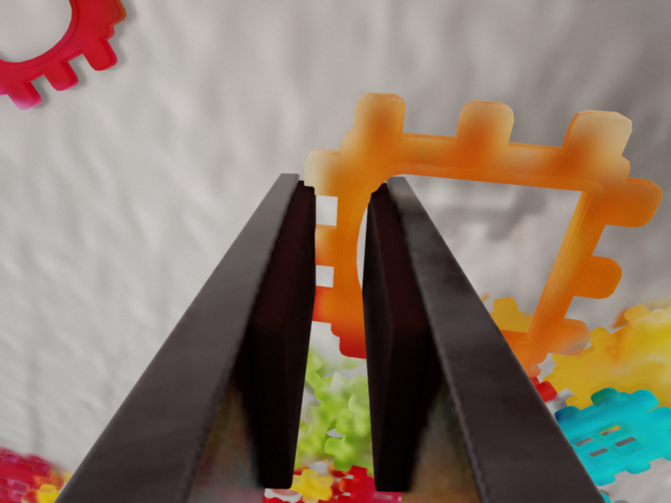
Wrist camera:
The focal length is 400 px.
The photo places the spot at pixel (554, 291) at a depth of seven centimetres.
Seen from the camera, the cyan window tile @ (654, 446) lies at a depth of sixteen centimetres.
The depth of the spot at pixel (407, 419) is four centimetres.
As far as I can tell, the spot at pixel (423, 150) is six centimetres from the camera.
